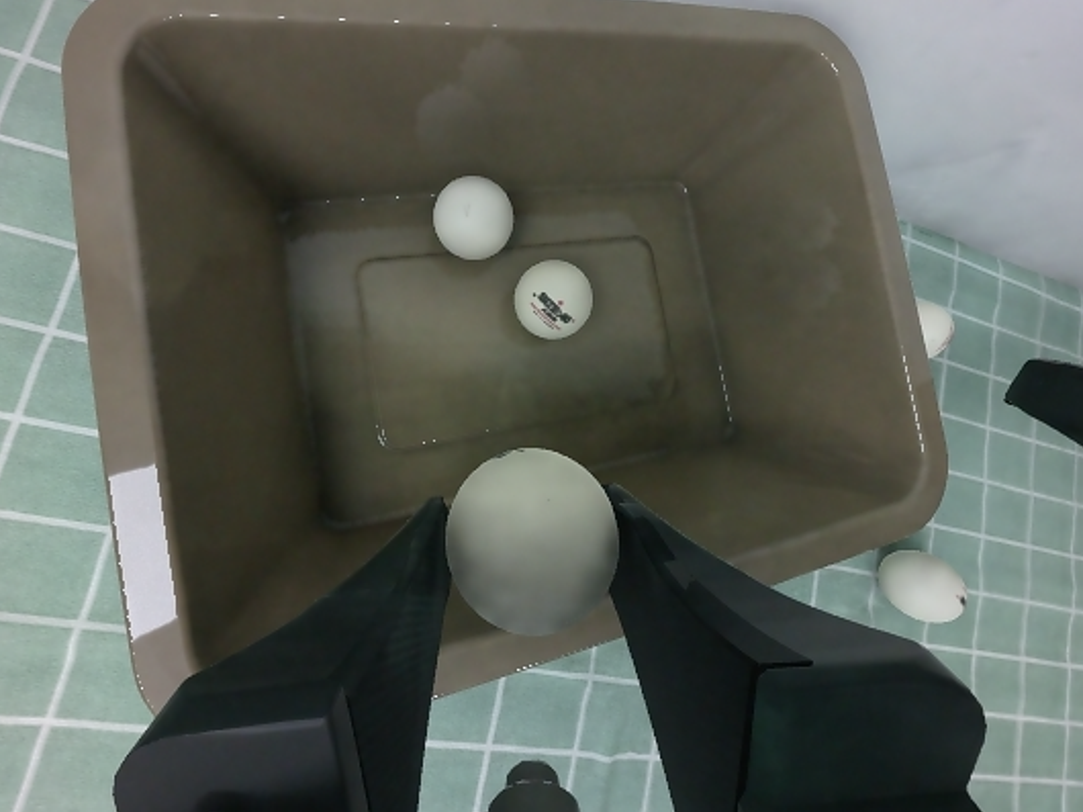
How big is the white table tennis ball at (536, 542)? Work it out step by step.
Real size ≈ 3.7 cm
Opposite edges: (445, 542), (619, 542)
Size in the image = 619 − 445 = 174 px
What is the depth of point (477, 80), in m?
0.17
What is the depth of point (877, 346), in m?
0.20
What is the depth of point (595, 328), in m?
0.25
